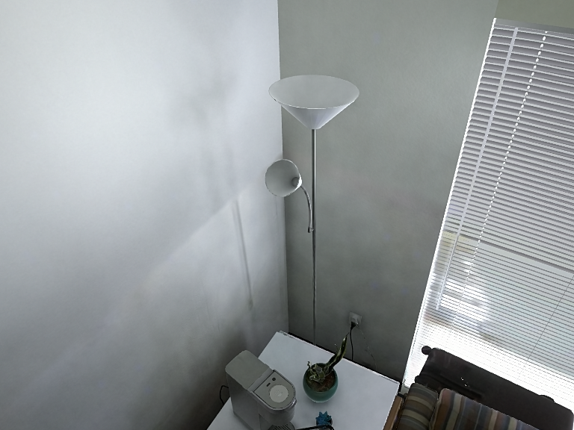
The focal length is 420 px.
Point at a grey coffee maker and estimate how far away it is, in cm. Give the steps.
Position in the image: (249, 375)
Endpoints: (227, 365), (288, 422)
Apparent span = √((288 - 227)² + (422 - 365)²) = 83 px
Real span ≈ 28.8 cm
Depth = focal length × real span / apparent span = 420 × 28.8 / 83 = 145.7 cm
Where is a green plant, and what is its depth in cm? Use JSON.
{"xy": [326, 383], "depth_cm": 168.1}
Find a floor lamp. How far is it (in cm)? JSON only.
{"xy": [312, 98], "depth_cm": 140.7}
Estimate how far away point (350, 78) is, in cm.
157.9
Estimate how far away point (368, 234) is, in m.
1.946
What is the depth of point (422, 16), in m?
1.355
